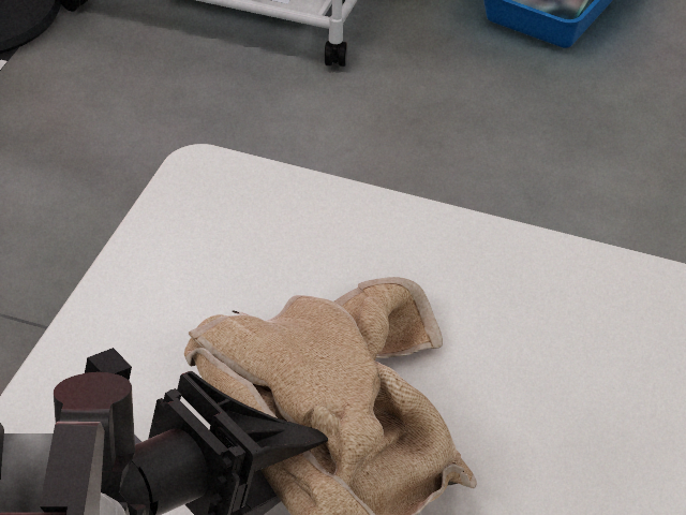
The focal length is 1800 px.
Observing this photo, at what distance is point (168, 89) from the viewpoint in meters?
3.195

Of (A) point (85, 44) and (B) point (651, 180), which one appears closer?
(B) point (651, 180)

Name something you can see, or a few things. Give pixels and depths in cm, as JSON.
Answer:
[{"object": "blue bin", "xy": [505, 12], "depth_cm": 326.8}]

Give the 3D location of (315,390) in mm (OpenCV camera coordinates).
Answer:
(-22, 107, 1452)

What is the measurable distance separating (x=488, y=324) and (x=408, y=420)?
0.693 ft

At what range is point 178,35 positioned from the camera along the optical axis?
3306 mm

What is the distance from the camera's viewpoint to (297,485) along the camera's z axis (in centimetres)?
140.1

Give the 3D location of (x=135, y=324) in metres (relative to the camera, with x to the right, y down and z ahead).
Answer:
(-0.194, 0.063, 1.684)

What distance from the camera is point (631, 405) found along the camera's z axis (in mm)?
1600

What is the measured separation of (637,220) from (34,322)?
3.210ft

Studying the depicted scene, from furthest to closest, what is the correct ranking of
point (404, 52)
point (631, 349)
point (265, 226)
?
point (404, 52)
point (265, 226)
point (631, 349)

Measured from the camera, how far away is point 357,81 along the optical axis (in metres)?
3.202

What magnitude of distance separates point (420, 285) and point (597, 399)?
21.1cm

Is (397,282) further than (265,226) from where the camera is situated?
No

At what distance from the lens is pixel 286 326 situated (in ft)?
5.026

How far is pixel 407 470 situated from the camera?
57.56 inches

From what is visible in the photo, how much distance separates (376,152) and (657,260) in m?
1.368

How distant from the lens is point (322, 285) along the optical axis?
5.623ft
